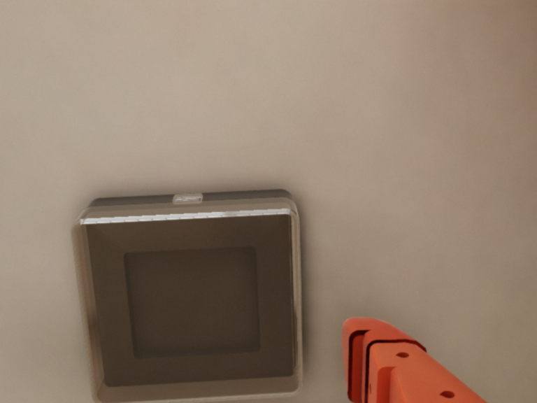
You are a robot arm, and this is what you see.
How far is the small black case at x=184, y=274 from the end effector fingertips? Approximately 3 cm.
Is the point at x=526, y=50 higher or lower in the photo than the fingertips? Higher.
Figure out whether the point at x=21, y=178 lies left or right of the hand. Left.
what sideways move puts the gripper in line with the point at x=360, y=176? 2 cm to the right.
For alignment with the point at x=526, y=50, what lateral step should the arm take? 6 cm to the right.
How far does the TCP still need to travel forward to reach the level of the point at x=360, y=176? Approximately 5 cm.
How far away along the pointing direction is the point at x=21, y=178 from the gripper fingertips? Approximately 4 cm.
